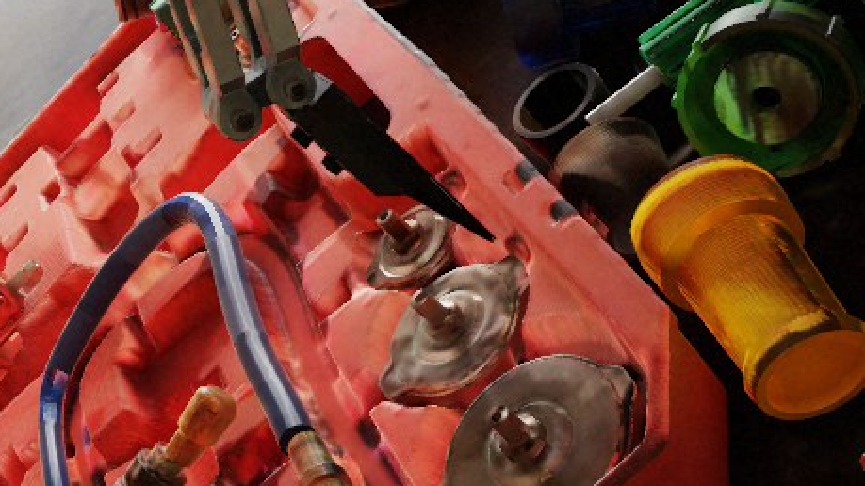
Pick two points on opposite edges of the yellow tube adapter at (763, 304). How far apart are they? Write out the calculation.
Physical size ≈ 9.0 cm
Opposite edges: (673, 169), (833, 408)
Size in the image = √((833 - 673)² + (408 - 169)²) = 288 px
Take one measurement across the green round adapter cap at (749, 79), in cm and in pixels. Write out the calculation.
Physical size ≈ 5.7 cm
Opposite edges: (686, 62), (858, 110)
Size in the image = √((858 - 686)² + (110 - 62)²) = 179 px
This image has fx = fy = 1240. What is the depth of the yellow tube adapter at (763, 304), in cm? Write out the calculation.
Depth = focal length × physical size / size in the image = 1240 × 9.0 / 288 = 38.8 cm
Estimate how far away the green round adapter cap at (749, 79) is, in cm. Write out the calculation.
Depth = focal length × physical size / size in the image = 1240 × 5.7 / 179 = 39.5 cm
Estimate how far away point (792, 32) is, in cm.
41.9
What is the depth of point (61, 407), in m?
0.62
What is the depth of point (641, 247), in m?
0.42
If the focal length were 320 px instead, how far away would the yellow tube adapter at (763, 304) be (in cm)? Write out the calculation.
Depth = focal length × physical size / size in the image = 320 × 9.0 / 288 = 10.0 cm
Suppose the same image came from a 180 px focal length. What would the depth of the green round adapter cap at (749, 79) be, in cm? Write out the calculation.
Depth = focal length × physical size / size in the image = 180 × 5.7 / 179 = 5.7 cm
